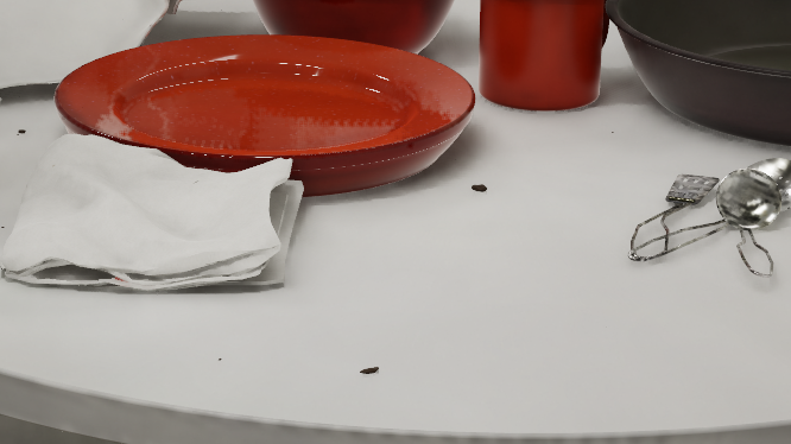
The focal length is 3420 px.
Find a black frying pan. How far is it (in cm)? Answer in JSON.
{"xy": [717, 16], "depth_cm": 237.2}
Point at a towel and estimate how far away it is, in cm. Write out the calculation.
Location: (124, 210)
Edge pixels: (20, 203), (290, 236)
Span in the image = sqrt((290 - 20)^2 + (236 - 203)^2) = 272 px
Physical span ≈ 15.6 cm
Depth = focal length * physical span / span in the image = 3420 * 15.6 / 272 = 196.1 cm
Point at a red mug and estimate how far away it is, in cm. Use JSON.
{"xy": [559, 2], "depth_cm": 220.2}
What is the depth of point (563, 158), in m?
2.127
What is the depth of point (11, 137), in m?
2.145
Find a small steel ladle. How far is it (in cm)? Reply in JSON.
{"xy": [742, 201], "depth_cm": 201.2}
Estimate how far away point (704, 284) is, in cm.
190.7
